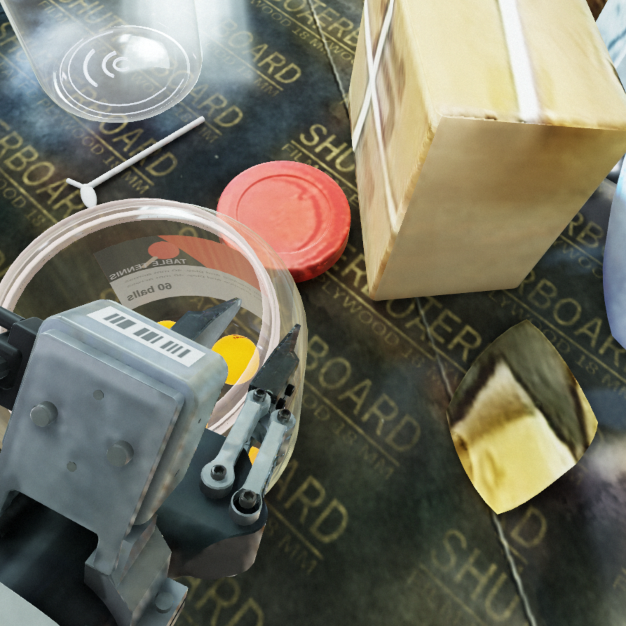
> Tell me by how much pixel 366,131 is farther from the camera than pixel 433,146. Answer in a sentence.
Pixel 366,131 sits 174 millimeters further back.
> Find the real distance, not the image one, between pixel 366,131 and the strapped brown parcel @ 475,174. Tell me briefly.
About 179 millimeters.
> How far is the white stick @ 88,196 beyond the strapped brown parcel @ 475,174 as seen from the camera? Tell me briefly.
Around 166 millimeters, I think.
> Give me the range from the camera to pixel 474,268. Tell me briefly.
Around 498 millimeters.
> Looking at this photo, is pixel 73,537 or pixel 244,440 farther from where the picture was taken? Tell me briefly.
Looks like pixel 244,440.
